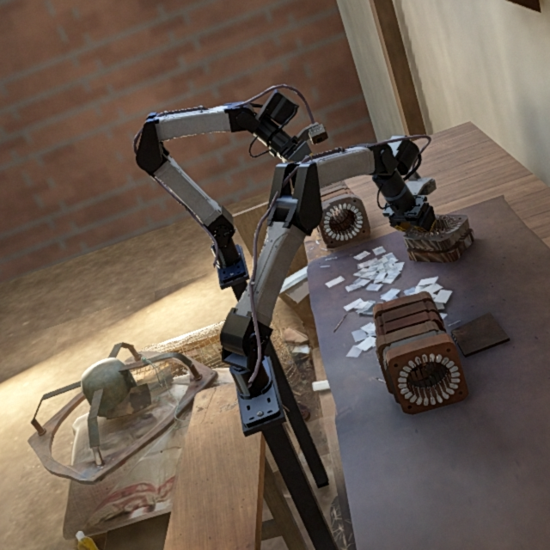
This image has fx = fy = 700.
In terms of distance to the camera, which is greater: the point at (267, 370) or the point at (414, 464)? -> The point at (267, 370)
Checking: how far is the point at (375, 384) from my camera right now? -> 128 cm
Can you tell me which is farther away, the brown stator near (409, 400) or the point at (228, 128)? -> The point at (228, 128)
